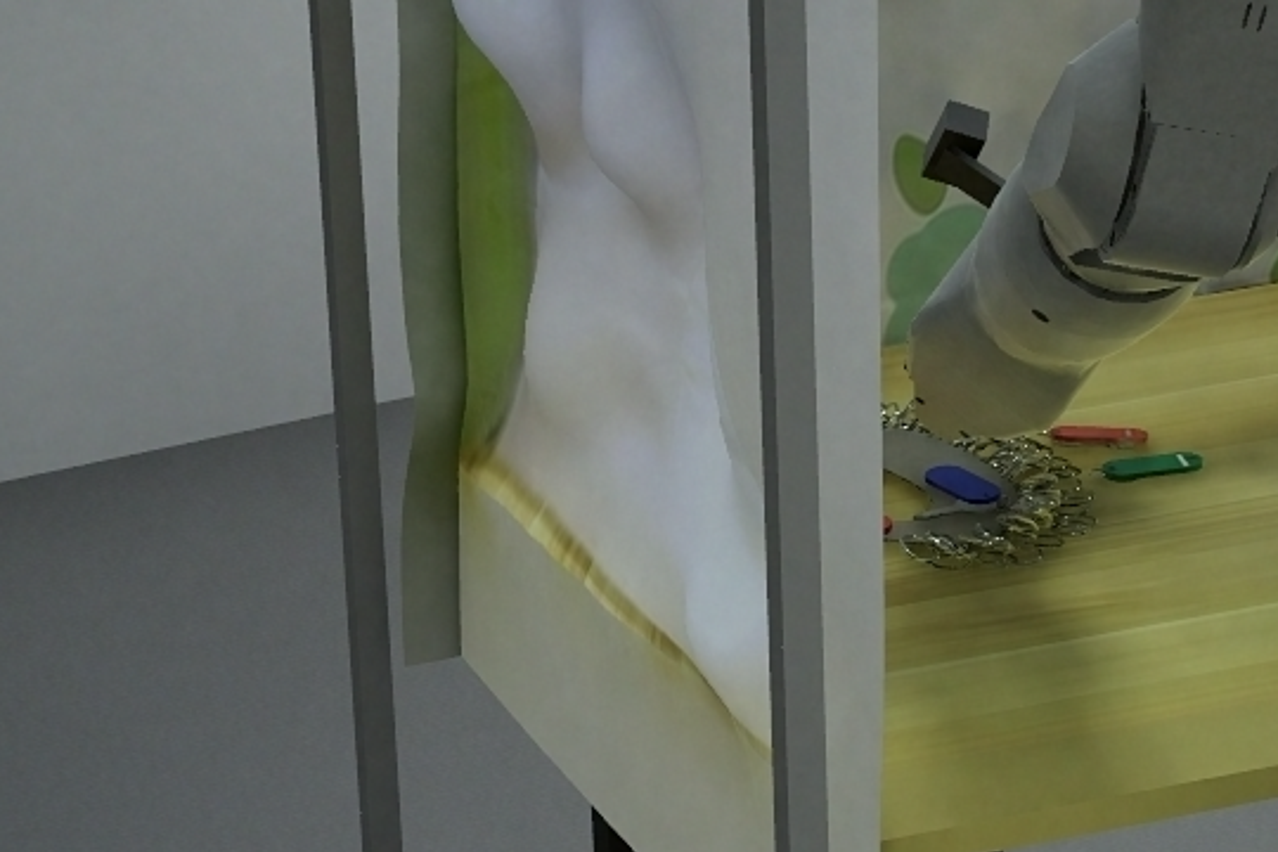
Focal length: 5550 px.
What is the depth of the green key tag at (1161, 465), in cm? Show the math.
Real span ~ 6.7 cm
Opposite edges: (1088, 474), (1204, 461)
Apparent span = sqrt((1204 - 1088)**2 + (474 - 461)**2) = 117 px
Distance = focal length * real span / apparent span = 5550 * 6.7 / 117 = 317.8 cm
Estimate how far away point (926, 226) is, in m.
3.33
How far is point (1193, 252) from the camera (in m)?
2.53
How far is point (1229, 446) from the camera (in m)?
3.18
